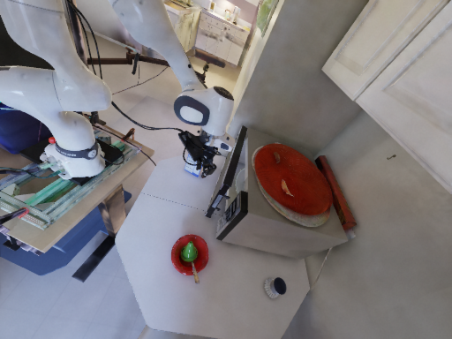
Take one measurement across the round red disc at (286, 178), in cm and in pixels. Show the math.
True size ≈ 37.3 cm
Opposite edges: (255, 157), (328, 206)
Apparent size = sqrt((328 - 255)^2 + (206 - 157)^2) = 88 px
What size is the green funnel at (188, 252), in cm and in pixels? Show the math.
True size ≈ 6.6 cm
Opposite edges: (183, 246), (194, 259)
Apparent size = sqrt((194 - 183)^2 + (259 - 246)^2) = 17 px
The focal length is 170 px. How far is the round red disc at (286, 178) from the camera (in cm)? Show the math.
Distance = focal length * true size / apparent size = 170 * 37.3 / 88 = 72.1 cm
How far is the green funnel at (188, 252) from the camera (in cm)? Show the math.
Distance = focal length * true size / apparent size = 170 * 6.6 / 17 = 66.0 cm
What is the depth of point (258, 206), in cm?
59.9
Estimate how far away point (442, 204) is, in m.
0.475
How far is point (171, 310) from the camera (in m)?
0.570
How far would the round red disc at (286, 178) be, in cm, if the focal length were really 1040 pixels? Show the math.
Distance = focal length * true size / apparent size = 1040 * 37.3 / 88 = 440.8 cm
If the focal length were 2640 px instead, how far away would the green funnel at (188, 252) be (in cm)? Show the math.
Distance = focal length * true size / apparent size = 2640 * 6.6 / 17 = 1024.9 cm
